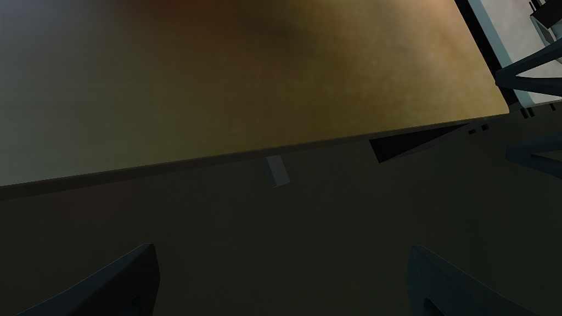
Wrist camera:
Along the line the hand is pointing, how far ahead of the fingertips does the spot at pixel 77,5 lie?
For the fingertips to be even with the spot at pixel 77,5, the arm must advance 7.4 inches.
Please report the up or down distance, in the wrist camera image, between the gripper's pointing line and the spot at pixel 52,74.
The vertical component of the spot at pixel 52,74's offset from the gripper axis, in the wrist image, is 0.8 inches up.
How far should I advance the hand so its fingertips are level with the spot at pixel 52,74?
Projected onto the approach axis, the distance from the fingertips to the spot at pixel 52,74 comes to 5.4 inches.
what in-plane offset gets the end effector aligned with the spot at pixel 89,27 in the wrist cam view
Pointing the fingers straight at the spot at pixel 89,27 calls for a shift of 5.2 inches to the left and 1.6 inches up.
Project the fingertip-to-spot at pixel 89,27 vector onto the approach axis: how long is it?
Measured along the approach axis, the fingertips are short of the spot at pixel 89,27 by 7.1 inches.
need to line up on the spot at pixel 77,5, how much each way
Lining the jaws up with the spot at pixel 77,5 requires a translation of 5.6 inches to the left and 2.1 inches up.
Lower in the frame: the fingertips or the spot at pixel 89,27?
In the frame, the fingertips appear lower than the spot at pixel 89,27.
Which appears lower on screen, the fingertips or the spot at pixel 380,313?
In the picture, the spot at pixel 380,313 appears lower than the fingertips.
